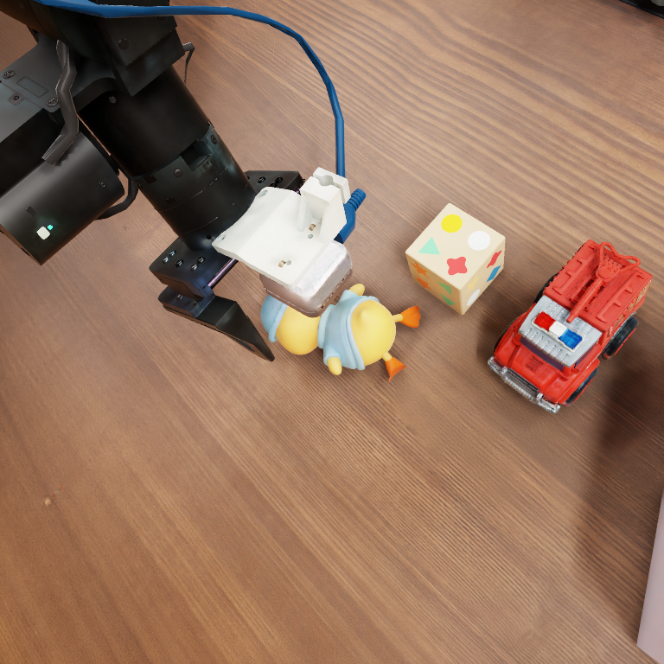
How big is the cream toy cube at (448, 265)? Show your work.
Actual size ≈ 6.7 cm
Opposite edges: (427, 291), (484, 224)
Size in pixels = √((484 - 427)² + (291 - 224)²) = 88 px
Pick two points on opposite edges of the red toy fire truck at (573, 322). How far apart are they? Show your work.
Actual size ≈ 6.3 cm
Opposite edges: (538, 292), (612, 355)
Size in pixels = √((612 - 538)² + (355 - 292)²) = 97 px
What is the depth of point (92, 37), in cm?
23.6
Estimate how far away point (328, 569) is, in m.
0.386
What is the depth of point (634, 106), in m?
0.444
